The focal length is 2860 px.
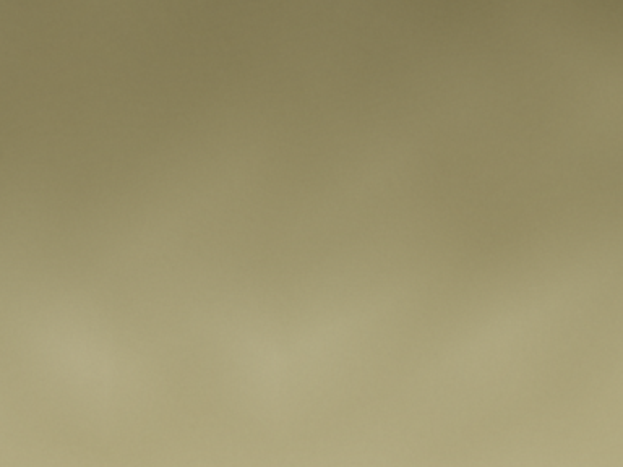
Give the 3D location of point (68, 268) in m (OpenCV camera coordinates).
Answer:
(-0.201, 0.029, 2.366)

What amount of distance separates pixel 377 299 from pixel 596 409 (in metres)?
0.236

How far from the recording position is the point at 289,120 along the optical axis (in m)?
2.261

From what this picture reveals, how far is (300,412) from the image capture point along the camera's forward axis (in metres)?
2.489

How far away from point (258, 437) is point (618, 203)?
40.1 cm

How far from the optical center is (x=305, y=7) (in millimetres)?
2184

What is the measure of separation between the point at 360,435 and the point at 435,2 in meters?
0.483

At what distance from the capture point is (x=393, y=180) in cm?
230.7

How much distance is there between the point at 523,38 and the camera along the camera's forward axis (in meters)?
2.209

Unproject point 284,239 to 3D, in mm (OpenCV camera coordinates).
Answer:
(-22, 5, 2348)

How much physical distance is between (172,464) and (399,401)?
0.701 feet

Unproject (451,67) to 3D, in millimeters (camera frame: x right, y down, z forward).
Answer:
(109, -129, 2227)

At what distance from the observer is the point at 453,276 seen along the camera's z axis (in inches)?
93.73

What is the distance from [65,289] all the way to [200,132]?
207mm

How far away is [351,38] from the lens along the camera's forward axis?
220.5 centimetres

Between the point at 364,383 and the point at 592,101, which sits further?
the point at 364,383

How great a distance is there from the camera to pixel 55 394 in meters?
2.468

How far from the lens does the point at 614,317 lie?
95.13 inches

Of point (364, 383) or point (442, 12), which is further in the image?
point (364, 383)

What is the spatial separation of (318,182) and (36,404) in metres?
0.352
